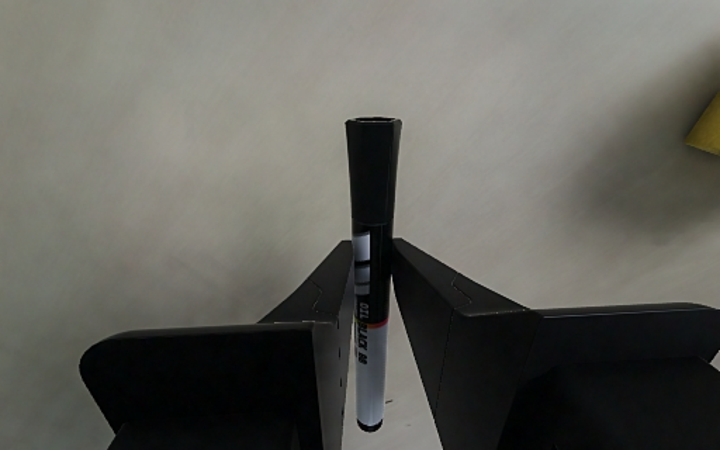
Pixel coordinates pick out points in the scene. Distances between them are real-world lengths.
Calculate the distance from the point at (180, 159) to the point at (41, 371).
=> 25.1 cm
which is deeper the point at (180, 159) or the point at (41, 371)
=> the point at (41, 371)
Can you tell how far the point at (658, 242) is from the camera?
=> 15.9 cm
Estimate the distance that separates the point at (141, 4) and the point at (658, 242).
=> 28.2 cm
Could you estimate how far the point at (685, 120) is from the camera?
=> 13.4 cm
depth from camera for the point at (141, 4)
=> 13.2 cm
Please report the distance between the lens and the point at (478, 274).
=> 17.6 cm
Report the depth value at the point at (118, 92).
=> 14.8 cm
